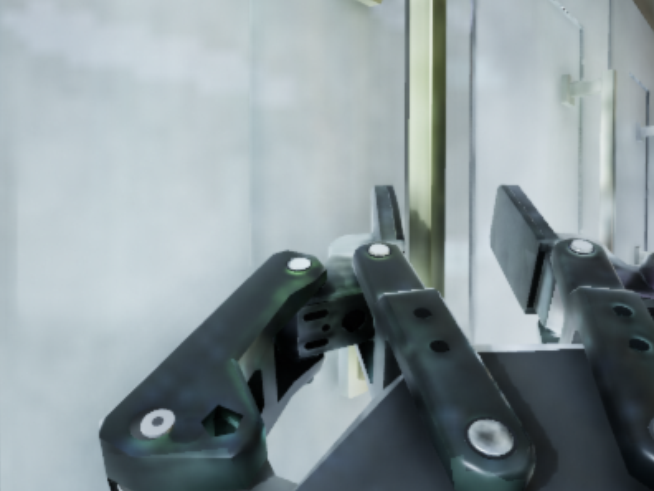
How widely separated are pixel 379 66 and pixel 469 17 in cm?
7.8

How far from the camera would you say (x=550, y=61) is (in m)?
0.340

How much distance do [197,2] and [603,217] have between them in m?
0.303

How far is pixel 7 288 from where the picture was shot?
0.330ft

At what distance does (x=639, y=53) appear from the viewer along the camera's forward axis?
1.824 feet

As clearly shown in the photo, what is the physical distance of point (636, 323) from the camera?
0.093 meters

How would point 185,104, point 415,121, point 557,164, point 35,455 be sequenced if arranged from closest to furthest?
point 35,455
point 185,104
point 415,121
point 557,164

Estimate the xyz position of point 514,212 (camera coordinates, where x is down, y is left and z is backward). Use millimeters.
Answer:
(-9, -52, -148)

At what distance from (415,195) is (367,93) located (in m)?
0.048

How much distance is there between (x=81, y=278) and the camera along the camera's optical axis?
111 millimetres

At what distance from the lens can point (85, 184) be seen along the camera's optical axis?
4.34 inches

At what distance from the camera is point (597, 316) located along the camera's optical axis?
0.310ft

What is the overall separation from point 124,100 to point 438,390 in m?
0.087

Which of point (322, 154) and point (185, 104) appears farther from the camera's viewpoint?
point (322, 154)

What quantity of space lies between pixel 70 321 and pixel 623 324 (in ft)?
0.337

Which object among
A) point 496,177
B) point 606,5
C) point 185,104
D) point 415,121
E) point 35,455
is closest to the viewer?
point 35,455

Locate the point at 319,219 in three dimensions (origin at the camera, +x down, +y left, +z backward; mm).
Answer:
(-8, 2, -171)

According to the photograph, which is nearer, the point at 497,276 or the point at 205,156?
the point at 205,156

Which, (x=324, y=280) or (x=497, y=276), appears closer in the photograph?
(x=324, y=280)

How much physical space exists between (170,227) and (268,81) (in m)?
0.052

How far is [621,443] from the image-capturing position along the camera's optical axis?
3.01 inches

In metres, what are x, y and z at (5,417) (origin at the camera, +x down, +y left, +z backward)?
(0.031, 0.058, -0.102)

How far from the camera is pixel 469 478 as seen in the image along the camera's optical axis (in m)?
0.070
